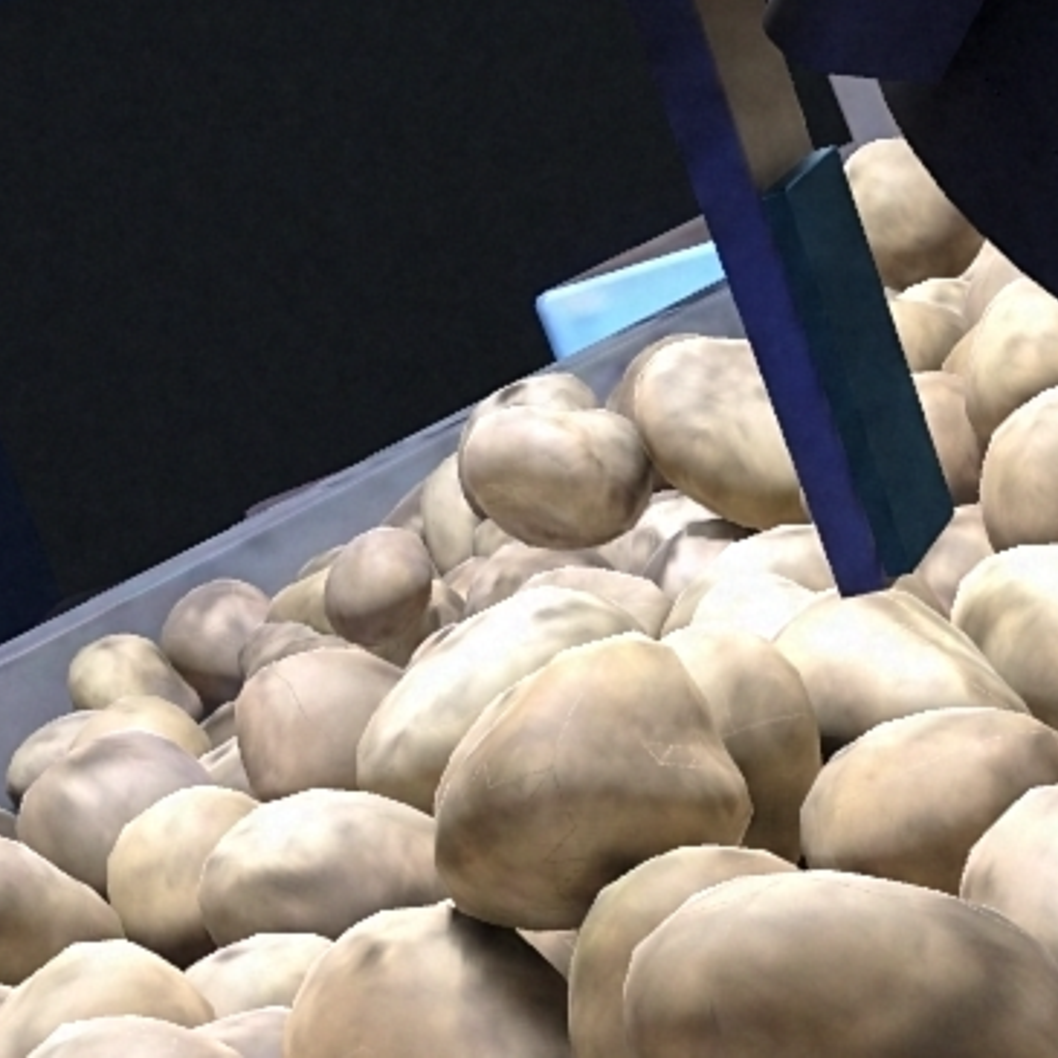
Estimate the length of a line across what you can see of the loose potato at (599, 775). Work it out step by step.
Actual size ≈ 4.7 cm
Edges: (435, 859), (712, 718)
Apparent size = sqrt((712 - 435)^2 + (859 - 718)^2) = 311 px
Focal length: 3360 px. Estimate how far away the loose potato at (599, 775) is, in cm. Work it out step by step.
Depth = focal length * actual size / apparent size = 3360 * 4.7 / 311 = 50.8 cm
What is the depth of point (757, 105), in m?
0.380
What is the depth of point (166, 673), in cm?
106.2
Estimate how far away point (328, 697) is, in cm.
75.1
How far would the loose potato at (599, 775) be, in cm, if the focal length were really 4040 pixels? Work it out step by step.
Depth = focal length * actual size / apparent size = 4040 * 4.7 / 311 = 61.1 cm
